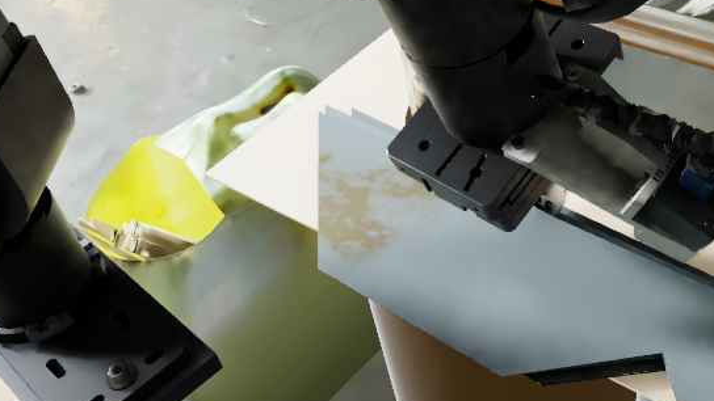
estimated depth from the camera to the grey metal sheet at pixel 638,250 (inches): 17.8
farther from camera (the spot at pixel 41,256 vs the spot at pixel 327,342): spot at pixel 327,342
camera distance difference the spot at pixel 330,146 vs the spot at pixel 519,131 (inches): 6.9
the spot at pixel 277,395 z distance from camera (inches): 37.4
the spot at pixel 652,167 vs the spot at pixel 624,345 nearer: spot at pixel 652,167
